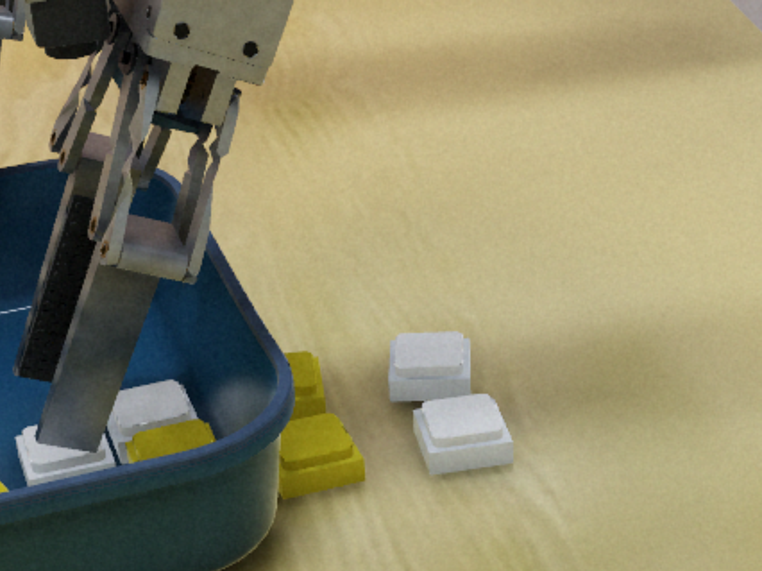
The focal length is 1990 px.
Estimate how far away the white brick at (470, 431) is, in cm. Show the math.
Physical span: about 3.4 cm
Edge pixels: (416, 439), (506, 427)
Span in the image = sqrt((506 - 416)^2 + (439 - 427)^2) = 91 px
Distance = focal length * physical span / span in the image = 1990 * 3.4 / 91 = 74.4 cm
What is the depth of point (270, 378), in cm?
68.3
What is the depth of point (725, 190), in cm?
91.1
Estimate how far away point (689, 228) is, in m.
0.88
